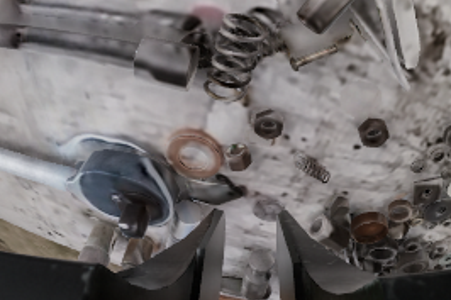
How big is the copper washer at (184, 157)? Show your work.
True size: about 3.1 cm
Opposite edges: (166, 157), (220, 157)
Apparent size = 220 - 166 = 54 px
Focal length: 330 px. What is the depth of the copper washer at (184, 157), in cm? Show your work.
Distance = focal length * true size / apparent size = 330 * 3.1 / 54 = 18.9 cm
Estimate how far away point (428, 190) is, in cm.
17.9
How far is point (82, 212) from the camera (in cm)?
22.9
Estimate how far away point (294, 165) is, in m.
0.175
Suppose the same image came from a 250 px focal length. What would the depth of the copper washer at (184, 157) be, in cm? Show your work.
Distance = focal length * true size / apparent size = 250 * 3.1 / 54 = 14.4 cm
